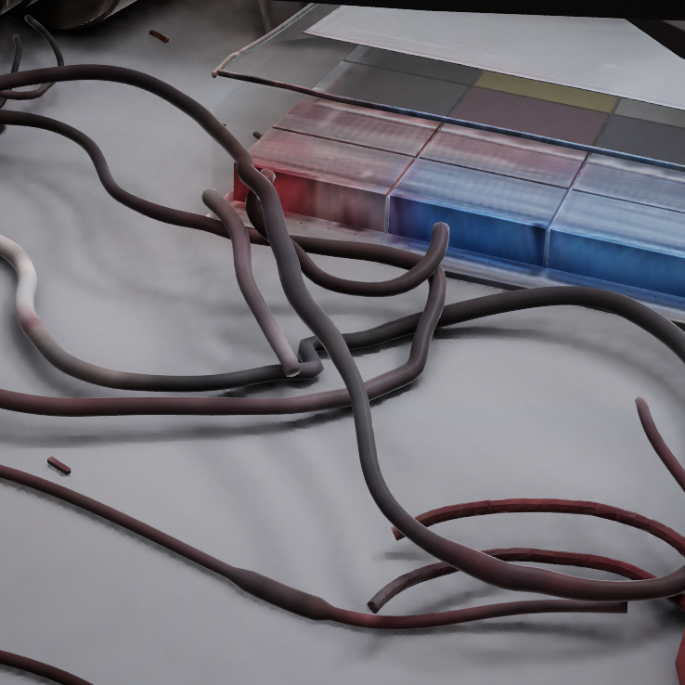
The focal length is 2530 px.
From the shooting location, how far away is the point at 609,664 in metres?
0.588

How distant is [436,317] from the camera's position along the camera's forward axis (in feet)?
2.299

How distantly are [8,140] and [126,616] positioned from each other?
0.255 m

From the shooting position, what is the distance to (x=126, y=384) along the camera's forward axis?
2.206ft

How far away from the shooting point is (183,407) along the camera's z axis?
660 mm

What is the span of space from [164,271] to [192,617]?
0.167 meters

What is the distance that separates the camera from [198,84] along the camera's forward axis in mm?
850

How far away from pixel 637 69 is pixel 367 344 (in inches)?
5.48

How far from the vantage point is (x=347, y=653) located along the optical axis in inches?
23.13

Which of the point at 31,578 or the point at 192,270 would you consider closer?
the point at 31,578

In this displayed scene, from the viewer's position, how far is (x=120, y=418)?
67.1cm

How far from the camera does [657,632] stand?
1.964ft

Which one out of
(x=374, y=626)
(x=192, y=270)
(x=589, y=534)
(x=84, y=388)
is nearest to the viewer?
(x=374, y=626)

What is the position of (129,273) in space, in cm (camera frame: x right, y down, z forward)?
(-6.2, -2.0, 73.8)

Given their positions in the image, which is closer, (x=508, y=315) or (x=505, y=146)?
(x=508, y=315)

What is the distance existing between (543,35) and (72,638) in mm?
294

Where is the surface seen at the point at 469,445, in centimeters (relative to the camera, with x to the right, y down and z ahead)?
(3.3, 2.7, 66.5)
